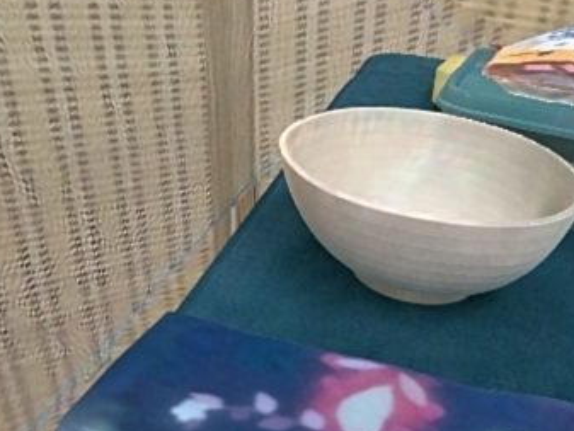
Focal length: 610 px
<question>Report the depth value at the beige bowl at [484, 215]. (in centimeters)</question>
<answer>27.7 centimeters</answer>
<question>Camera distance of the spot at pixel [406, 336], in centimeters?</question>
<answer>22.2 centimeters</answer>
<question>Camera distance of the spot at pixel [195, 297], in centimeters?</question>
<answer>24.1 centimeters</answer>
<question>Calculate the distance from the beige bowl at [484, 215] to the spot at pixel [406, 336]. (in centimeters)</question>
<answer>8.5 centimeters</answer>
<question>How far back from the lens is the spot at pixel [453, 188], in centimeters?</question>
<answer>29.1 centimeters</answer>
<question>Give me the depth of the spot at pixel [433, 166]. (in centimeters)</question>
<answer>29.6 centimeters</answer>
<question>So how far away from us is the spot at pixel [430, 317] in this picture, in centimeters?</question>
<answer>23.4 centimeters</answer>
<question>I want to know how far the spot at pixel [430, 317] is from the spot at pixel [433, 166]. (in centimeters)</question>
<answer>9.0 centimeters</answer>
